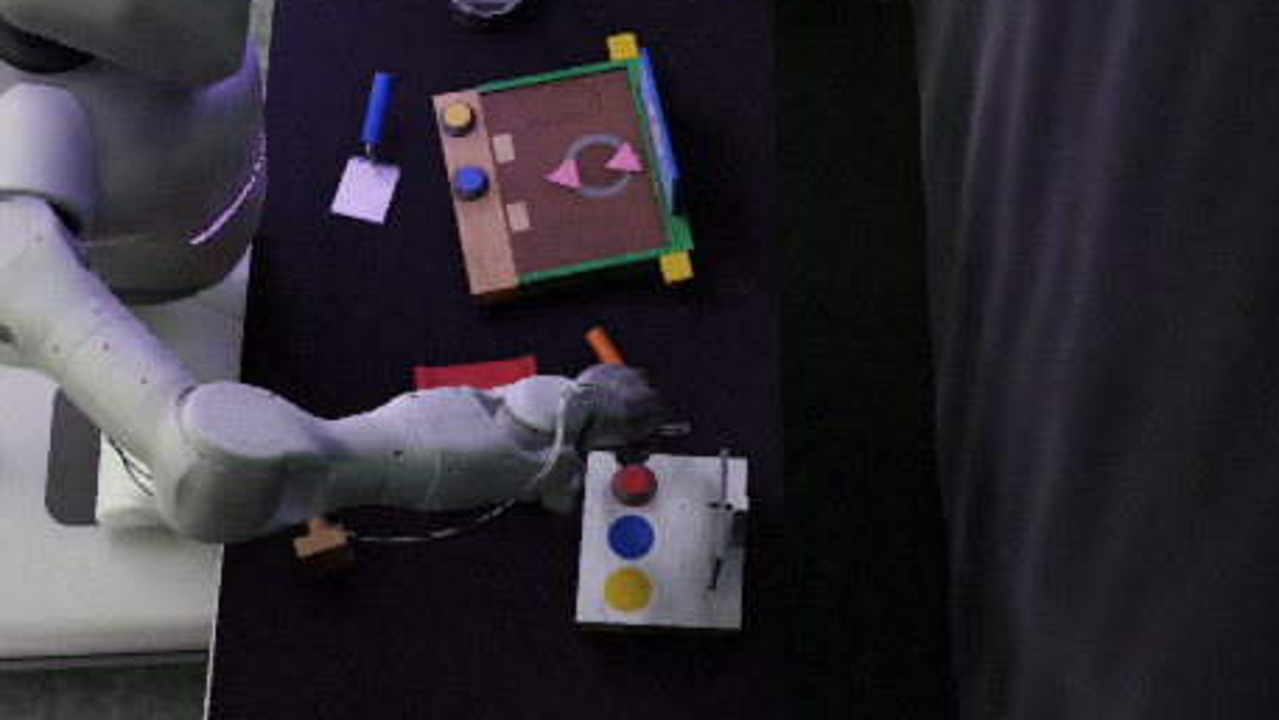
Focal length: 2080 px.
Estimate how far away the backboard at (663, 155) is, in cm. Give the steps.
Real size ≈ 17.5 cm
Opposite edges: (640, 63), (677, 208)
Apparent size = √((677 - 640)² + (208 - 63)²) = 150 px
Distance from the camera = focal length · real size / apparent size = 2080 · 17.5 / 150 = 242.7 cm
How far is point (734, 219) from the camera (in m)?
2.424
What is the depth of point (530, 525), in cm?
226.6
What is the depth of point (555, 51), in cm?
251.1
